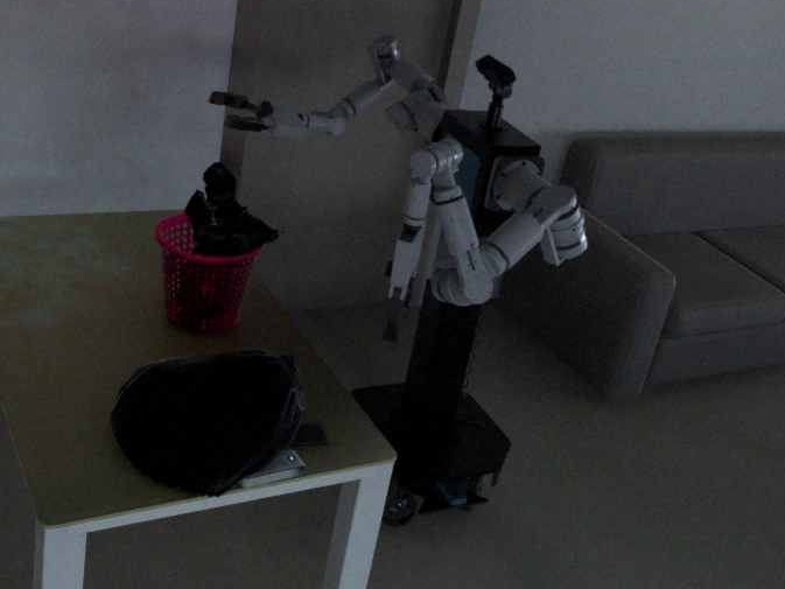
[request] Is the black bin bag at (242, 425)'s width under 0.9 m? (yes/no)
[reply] yes
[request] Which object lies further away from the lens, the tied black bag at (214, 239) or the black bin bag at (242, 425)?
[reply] tied black bag
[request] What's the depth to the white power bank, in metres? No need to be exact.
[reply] 2.3
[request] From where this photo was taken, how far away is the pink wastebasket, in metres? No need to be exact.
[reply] 2.8
